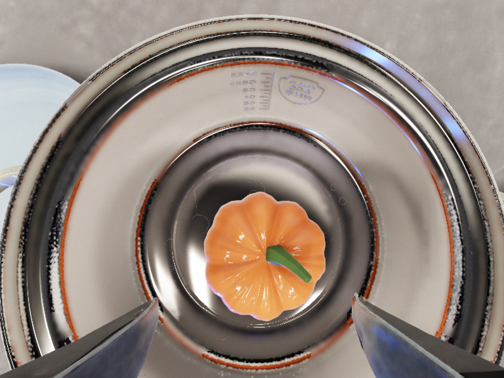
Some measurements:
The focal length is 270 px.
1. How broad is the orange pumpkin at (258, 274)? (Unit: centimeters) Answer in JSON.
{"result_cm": 7.2}
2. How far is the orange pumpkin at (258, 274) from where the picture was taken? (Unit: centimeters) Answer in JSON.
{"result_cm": 15.1}
